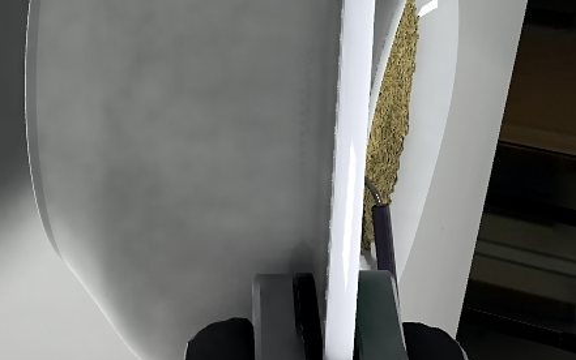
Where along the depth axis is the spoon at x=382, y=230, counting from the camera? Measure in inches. 22.7 inches
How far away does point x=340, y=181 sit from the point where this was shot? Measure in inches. 3.3 inches
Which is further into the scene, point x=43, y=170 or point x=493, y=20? point x=493, y=20
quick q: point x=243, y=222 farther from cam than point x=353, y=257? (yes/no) yes
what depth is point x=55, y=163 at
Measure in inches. 5.2 inches
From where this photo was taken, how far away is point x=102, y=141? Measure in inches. 4.7 inches
